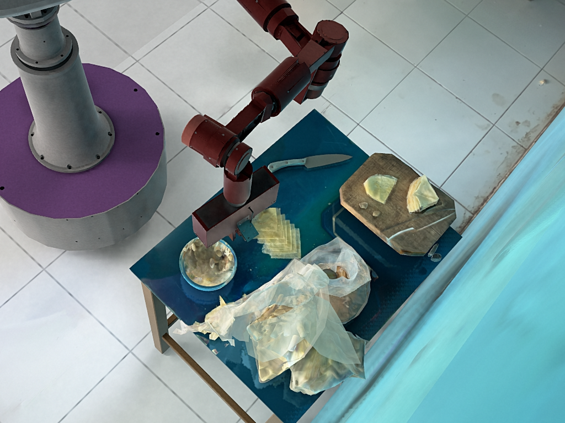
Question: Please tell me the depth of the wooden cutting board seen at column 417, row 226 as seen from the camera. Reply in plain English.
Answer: The depth is 1.42 metres.

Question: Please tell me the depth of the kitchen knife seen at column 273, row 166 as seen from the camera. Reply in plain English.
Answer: The depth is 1.48 metres.

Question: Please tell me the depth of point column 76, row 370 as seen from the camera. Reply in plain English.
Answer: The depth is 1.97 metres.

